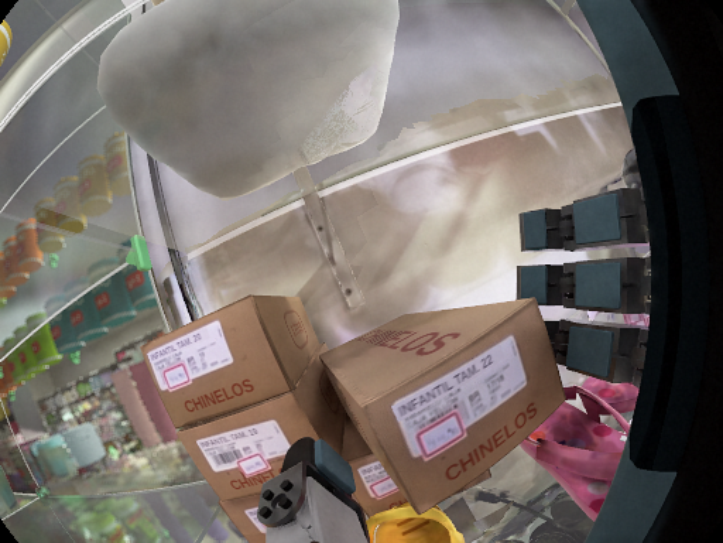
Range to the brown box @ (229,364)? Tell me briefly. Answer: Close to 16.4 centimetres.
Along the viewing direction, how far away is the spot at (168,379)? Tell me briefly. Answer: Roughly 16.1 centimetres from the viewpoint.
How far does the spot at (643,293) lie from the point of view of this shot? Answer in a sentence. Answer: It's 9.7 centimetres away.
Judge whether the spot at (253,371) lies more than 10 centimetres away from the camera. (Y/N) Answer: Y
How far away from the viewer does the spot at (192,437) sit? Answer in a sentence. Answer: I'd say 15.8 centimetres.
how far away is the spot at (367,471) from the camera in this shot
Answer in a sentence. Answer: Its depth is about 17.0 centimetres.
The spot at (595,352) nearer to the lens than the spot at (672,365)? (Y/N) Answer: N
